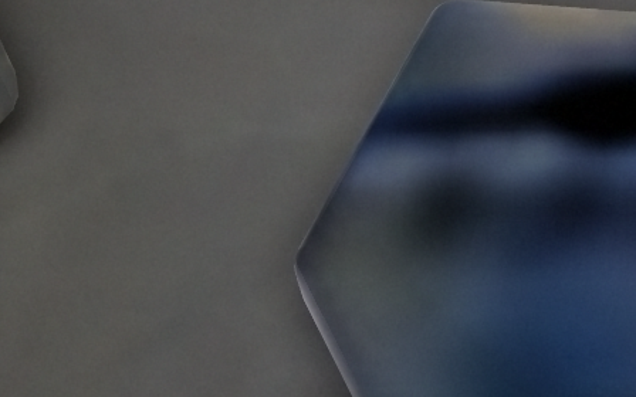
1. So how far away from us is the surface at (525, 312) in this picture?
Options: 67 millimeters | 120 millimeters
120 millimeters
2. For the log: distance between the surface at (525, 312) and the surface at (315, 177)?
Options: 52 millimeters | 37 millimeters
52 millimeters
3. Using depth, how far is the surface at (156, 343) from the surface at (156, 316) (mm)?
4 millimeters
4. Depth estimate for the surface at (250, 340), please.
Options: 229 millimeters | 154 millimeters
154 millimeters
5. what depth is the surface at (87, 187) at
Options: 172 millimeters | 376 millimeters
172 millimeters
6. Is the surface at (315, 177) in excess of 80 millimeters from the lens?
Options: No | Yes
Yes
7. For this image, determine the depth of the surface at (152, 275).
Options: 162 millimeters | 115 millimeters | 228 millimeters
162 millimeters
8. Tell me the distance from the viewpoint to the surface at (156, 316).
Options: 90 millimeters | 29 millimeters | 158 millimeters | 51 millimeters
158 millimeters
